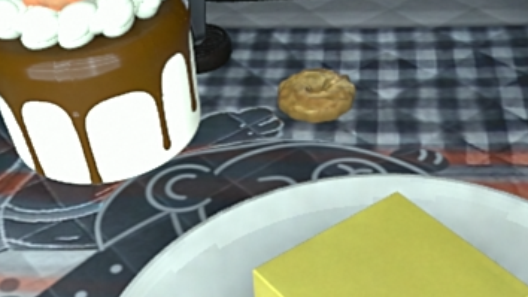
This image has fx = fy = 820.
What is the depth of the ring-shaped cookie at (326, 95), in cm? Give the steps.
Real size ~ 3.9 cm
Endpoints: (277, 95), (354, 95)
Apparent size = 354 - 277 = 77 px
Depth = focal length * real size / apparent size = 820 * 3.9 / 77 = 41.5 cm
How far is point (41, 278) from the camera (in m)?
0.342
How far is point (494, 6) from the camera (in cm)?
47.6
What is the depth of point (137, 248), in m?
0.351
